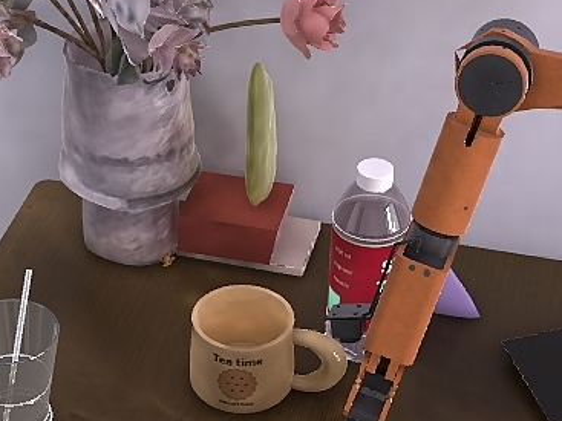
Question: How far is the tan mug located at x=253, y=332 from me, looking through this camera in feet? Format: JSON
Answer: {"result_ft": 4.8}

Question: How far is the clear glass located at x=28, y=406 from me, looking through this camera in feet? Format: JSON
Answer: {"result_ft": 4.4}

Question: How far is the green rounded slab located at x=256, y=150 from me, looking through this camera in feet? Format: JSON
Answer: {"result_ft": 4.8}

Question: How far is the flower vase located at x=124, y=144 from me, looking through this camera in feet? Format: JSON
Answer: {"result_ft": 4.9}

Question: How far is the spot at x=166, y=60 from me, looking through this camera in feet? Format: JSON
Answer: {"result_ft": 4.3}

